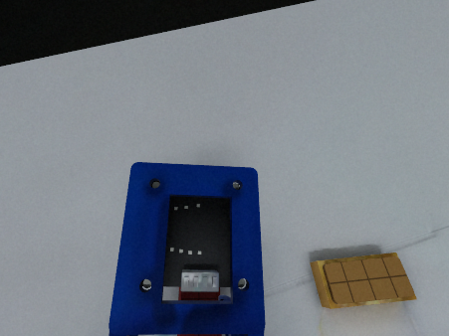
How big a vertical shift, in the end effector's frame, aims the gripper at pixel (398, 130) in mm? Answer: Approximately 102 mm up.
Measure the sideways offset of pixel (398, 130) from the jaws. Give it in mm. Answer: From here, 218 mm to the right.
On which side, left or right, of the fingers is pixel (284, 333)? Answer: Pretty sure it's right.
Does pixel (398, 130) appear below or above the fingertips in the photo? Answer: Pixel (398, 130) appears above the fingertips in the photo.
